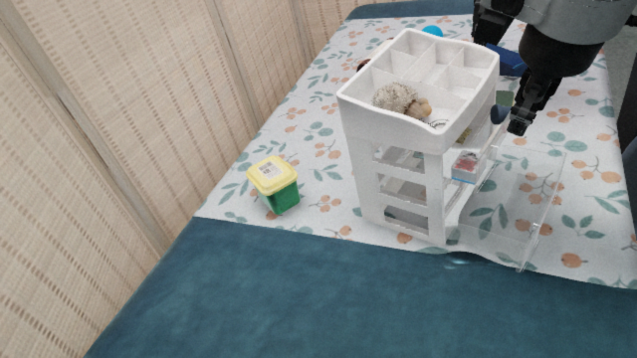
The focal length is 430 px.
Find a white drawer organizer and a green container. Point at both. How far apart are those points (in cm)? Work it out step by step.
White drawer organizer: at (399, 158), depth ≈ 60.1 cm
Green container: at (284, 196), depth ≈ 76.1 cm
Gap in the image plane ≈ 18.6 cm
Depth gap = 76.1 - 60.1 = 16.0 cm
Straight-line distance = sqrt(gap in the image plane^2 + depth gap^2) = sqrt(18.6^2 + 16.0^2) = 24.5 cm
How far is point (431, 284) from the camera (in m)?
0.609
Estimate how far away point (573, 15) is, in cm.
37.7
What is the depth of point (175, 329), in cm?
64.5
